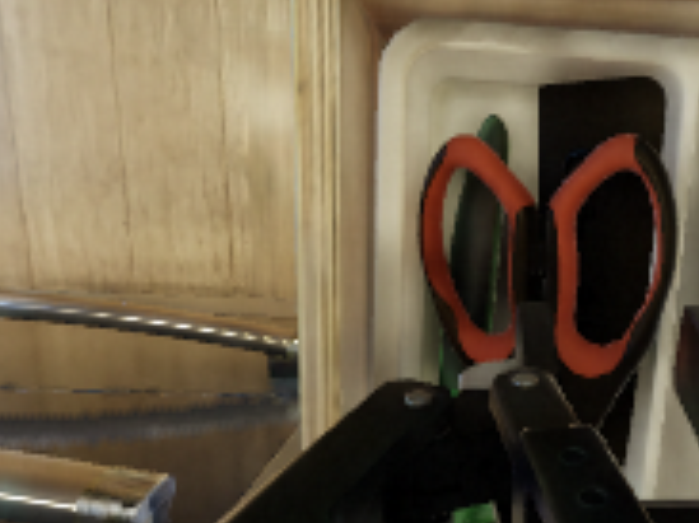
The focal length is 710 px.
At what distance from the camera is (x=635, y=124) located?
23.7 cm

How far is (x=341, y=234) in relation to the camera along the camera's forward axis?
8.07 inches

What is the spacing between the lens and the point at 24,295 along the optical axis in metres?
0.641

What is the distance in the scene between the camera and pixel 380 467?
0.102m

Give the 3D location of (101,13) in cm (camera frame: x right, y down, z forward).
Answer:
(-29.2, -30.3, 108.7)

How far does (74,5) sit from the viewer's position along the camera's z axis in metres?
1.093

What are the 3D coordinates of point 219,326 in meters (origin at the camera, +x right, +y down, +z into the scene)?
(-0.094, 0.058, 0.609)

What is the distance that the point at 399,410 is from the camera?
0.114m

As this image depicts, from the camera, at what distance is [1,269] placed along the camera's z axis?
1.152 metres

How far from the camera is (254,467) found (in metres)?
0.411

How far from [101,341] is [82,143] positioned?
428mm
